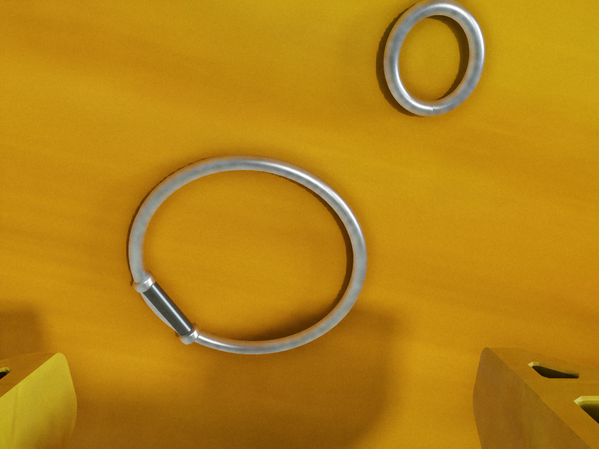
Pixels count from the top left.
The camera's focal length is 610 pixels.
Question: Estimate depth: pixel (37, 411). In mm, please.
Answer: 92mm or so.

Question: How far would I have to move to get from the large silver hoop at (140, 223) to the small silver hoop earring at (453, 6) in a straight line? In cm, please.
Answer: Looks like 7.3cm.

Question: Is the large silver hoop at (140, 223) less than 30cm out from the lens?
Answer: Yes

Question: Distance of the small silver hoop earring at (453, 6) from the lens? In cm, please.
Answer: Estimated at 10.4cm.

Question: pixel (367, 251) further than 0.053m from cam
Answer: Yes

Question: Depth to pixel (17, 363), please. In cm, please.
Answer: It's roughly 9.3cm from the lens.

